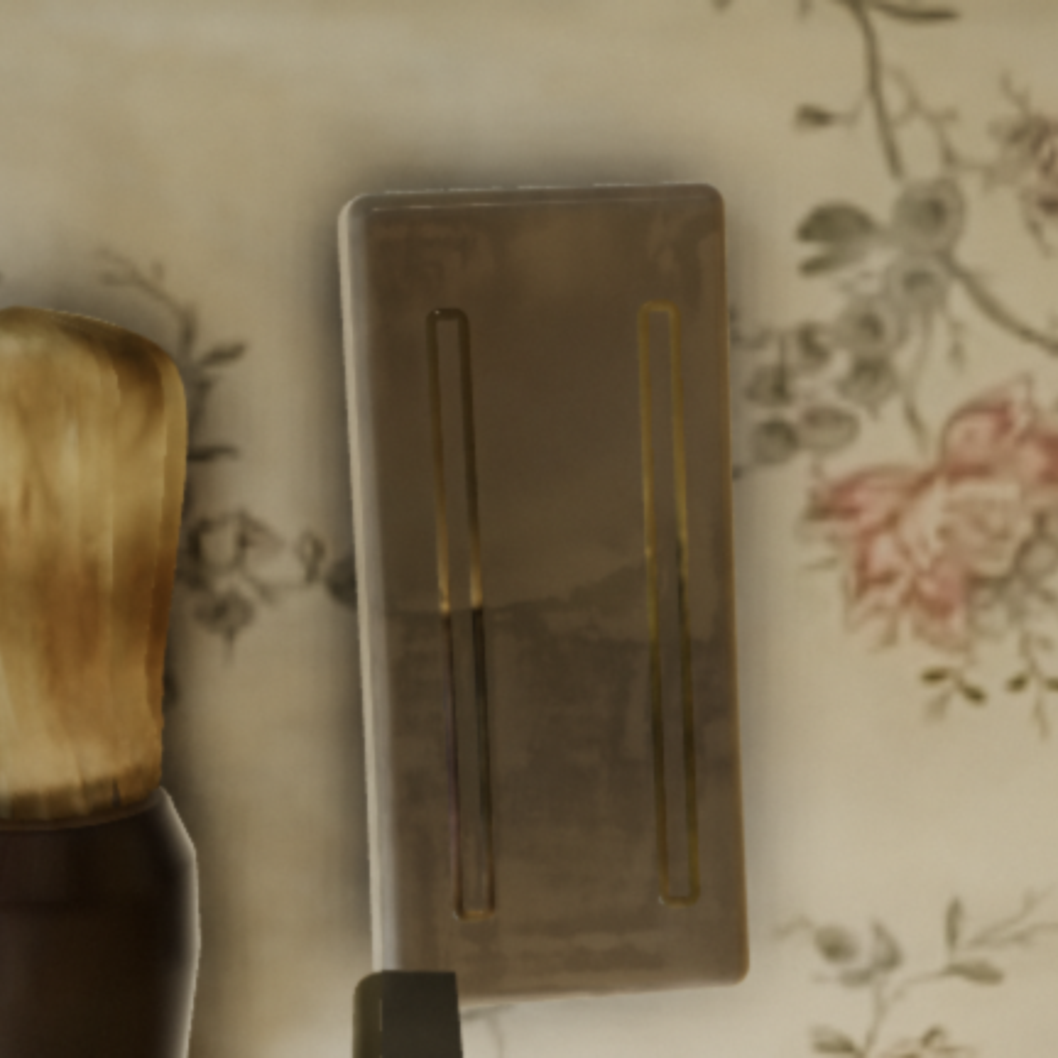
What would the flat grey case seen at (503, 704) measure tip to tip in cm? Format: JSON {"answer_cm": 9.4}
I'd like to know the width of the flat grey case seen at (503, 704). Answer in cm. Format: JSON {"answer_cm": 4.4}
